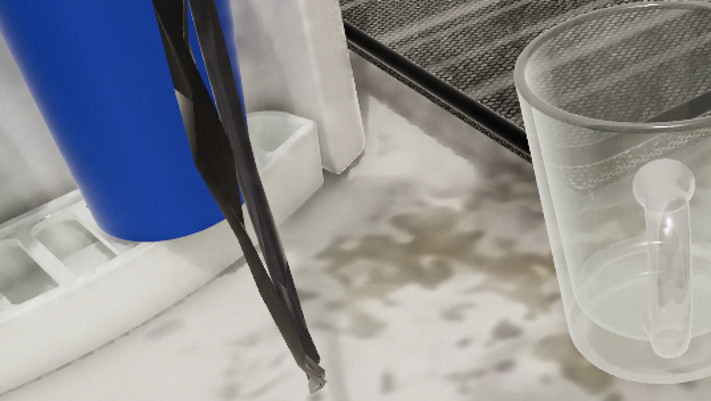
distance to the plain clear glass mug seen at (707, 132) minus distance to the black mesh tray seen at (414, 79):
-17.1 cm
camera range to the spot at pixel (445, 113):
47.5 cm
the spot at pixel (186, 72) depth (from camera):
10.1 cm
